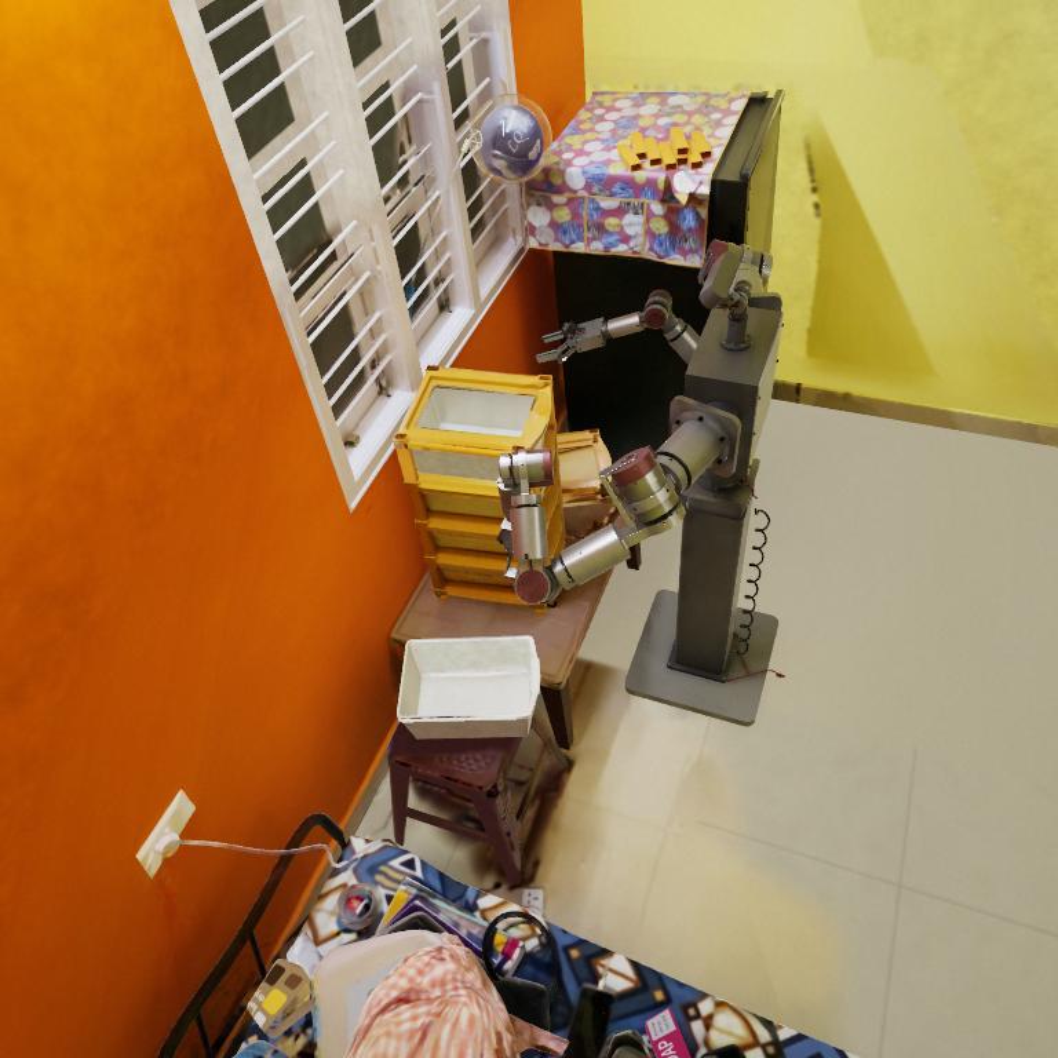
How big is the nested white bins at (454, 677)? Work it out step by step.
Actual span ≈ 35.9 cm
Edges: (401, 679), (539, 675)
Span in pixels = √((539 − 401)² + (679 − 675)²) = 138 px
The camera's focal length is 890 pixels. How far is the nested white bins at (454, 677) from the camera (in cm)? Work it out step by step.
Distance = focal length × actual span / span in pixels = 890 × 35.9 / 138 = 231.5 cm
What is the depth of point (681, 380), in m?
2.945
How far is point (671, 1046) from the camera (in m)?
1.864
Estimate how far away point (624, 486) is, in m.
1.777
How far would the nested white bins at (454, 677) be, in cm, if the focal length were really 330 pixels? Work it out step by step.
Distance = focal length × actual span / span in pixels = 330 × 35.9 / 138 = 85.8 cm
